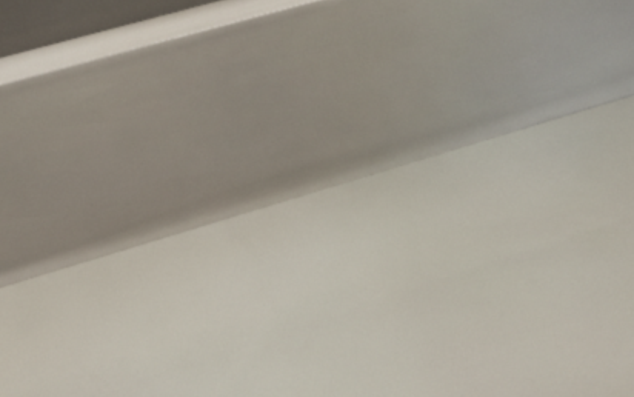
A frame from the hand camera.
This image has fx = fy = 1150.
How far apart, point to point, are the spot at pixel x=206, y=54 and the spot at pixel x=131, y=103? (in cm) 4.0cm.
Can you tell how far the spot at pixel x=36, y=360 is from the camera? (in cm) 50.5cm.
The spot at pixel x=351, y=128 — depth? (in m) 0.565m.
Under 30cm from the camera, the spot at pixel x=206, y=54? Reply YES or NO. NO.
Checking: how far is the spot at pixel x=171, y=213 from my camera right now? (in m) 0.555m.
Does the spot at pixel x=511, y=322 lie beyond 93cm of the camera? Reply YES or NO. NO.
